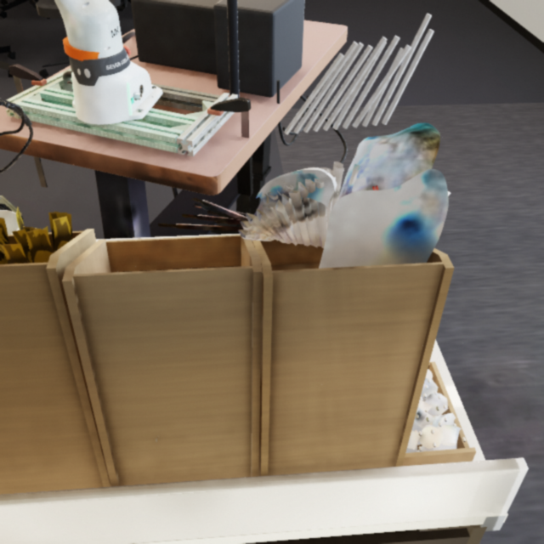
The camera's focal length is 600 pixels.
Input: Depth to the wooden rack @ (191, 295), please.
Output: 519 mm
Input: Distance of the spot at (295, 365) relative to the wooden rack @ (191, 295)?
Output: 129 mm
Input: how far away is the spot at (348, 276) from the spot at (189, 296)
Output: 139 mm
